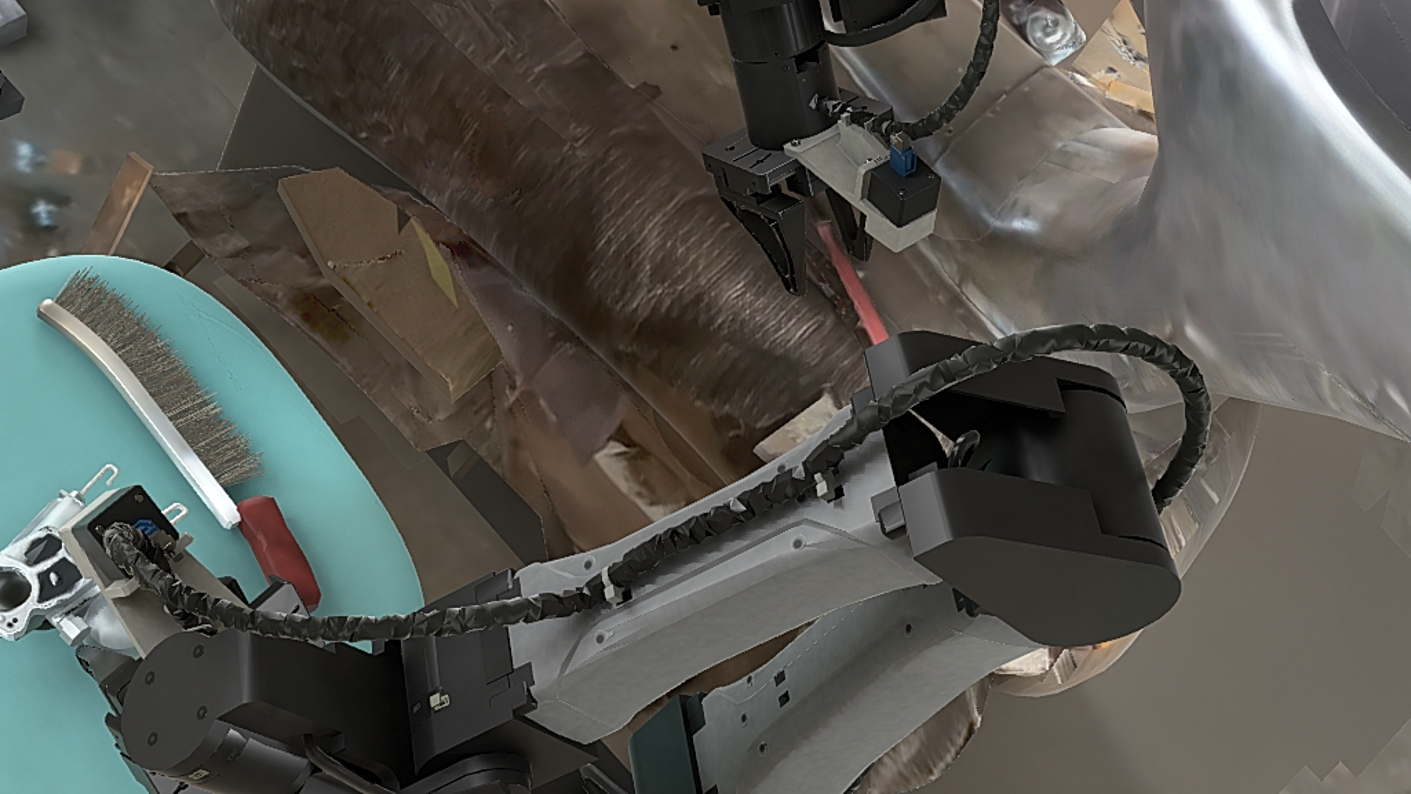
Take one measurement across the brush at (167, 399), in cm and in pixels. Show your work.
Real size: about 20.0 cm
Opposite edges: (66, 281), (309, 564)
Size in pixels = sqrt((309 - 66)^2 + (564 - 281)^2) = 373 px
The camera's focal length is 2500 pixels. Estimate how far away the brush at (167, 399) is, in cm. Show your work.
Distance = focal length * real size / size in pixels = 2500 * 20.0 / 373 = 134.0 cm
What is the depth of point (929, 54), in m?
1.543
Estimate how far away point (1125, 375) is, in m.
1.458
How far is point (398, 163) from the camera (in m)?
1.603
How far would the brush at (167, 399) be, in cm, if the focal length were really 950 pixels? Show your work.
Distance = focal length * real size / size in pixels = 950 * 20.0 / 373 = 50.9 cm
